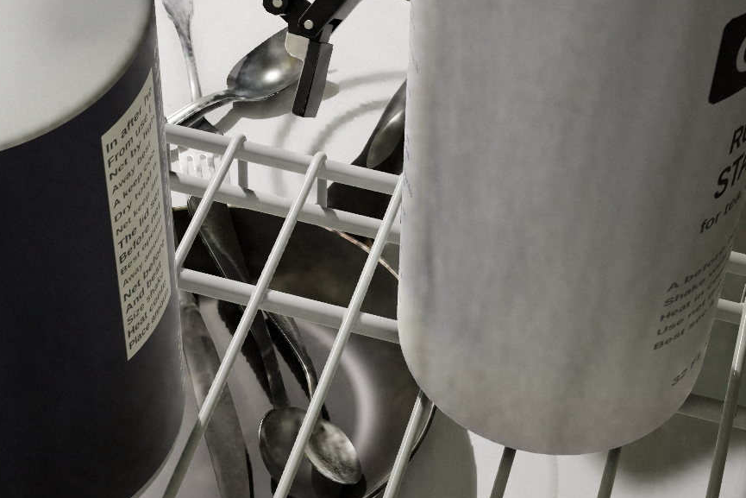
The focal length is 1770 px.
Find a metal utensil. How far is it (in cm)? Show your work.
Location: (224, 413)
Edges: (210, 457), (244, 448)
Size in pixels = √((244 - 210)² + (457 - 448)²) = 35 px
Actual size ≈ 1.6 cm
Distance from the camera = focal length · actual size / size in pixels = 1770 · 1.6 / 35 = 80.9 cm
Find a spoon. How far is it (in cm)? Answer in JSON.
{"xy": [259, 72], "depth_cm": 98.3}
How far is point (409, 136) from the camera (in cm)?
40.2
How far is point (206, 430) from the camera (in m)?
0.800
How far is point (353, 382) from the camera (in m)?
0.838
